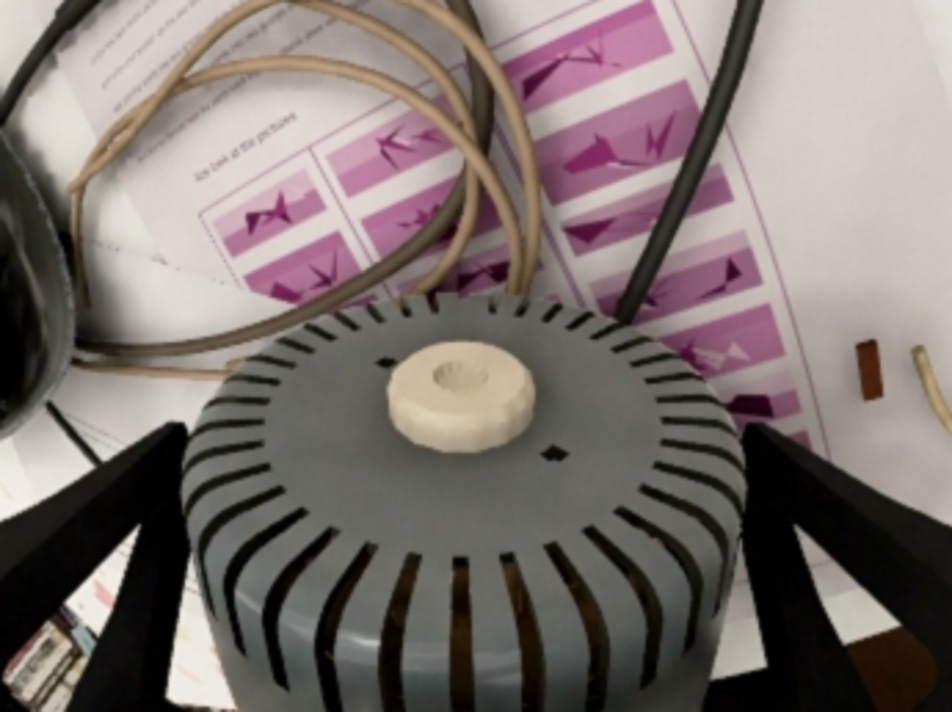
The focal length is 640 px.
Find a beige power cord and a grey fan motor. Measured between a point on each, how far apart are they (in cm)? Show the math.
Beige power cord: pixel (522, 128), depth ≈ 11.5 cm
Grey fan motor: pixel (470, 404), depth ≈ 8.5 cm
Offset across the image ≈ 4.5 cm
Depth offset = 11.5 - 8.5 = 3.0 cm
Total distance = √(offset across the image² + depth offset²) = √(4.5² + 3.0²) = 5.4 cm
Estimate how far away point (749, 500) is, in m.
0.10
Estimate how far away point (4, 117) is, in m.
0.16
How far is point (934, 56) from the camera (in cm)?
9.8
